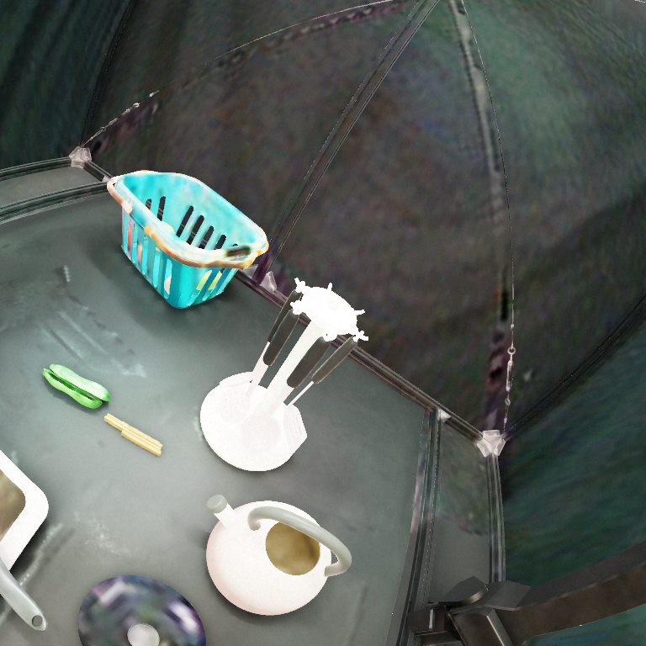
Measured from the camera, the farther of the green toy vegetable seen at 91,386 and the turquoise basket seen at 185,281 is the turquoise basket.
In this image, the light brown sticks seen at 130,434 is behind the spot at pixel 544,626 by roughly 15.2 centimetres.
From the lens, the spot at pixel 379,618 is about 26.7 centimetres away.
The distance from the toy turner seen at 338,358 to the toy kettle seen at 293,570 is 23.1 centimetres.
